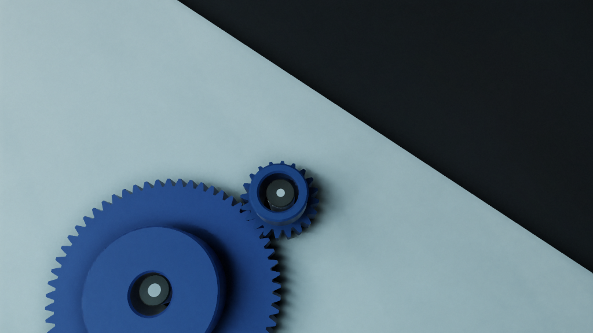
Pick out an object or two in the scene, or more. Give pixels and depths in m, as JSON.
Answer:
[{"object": "small blue gear", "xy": [301, 212], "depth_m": 0.102}]

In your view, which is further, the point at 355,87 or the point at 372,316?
the point at 355,87

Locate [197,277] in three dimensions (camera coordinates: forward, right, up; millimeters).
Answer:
(95, -24, -27)

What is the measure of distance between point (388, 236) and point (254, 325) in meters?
0.047

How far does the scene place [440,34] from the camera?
144mm

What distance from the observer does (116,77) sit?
13.1cm

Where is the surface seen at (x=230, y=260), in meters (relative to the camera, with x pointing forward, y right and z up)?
(0.106, -0.018, -0.026)

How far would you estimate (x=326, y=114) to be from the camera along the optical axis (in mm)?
128

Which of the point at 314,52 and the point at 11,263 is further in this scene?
the point at 314,52

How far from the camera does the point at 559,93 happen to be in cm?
13.9

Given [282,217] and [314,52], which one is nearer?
[282,217]

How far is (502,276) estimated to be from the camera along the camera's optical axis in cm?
11.6

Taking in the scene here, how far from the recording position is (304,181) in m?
0.101

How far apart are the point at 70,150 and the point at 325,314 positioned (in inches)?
3.74

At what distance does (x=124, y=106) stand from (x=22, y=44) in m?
0.044

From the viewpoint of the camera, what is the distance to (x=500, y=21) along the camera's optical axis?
146 mm

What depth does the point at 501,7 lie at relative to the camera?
0.485 feet

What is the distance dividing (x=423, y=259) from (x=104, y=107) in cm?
11.3
